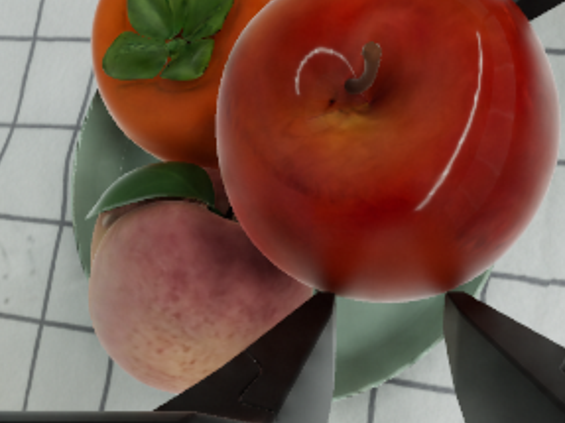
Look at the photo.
Question: Which has the larger distance to the camera, point (512, 394) or point (341, 276)? Format: JSON
Answer: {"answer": "point (341, 276)"}

Question: Please report the distance between the lens and the red apple at pixel (329, 142). Use millimeters. Format: JSON
Answer: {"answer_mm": 84}

Question: From where this photo was taken, how far away is point (453, 120) (millimeters)? Format: JSON
Answer: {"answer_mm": 75}

Question: Based on this photo, what's the distance between point (481, 40) and the red apple at pixel (329, 142) (millimeters)? Format: JSON
Answer: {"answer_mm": 31}

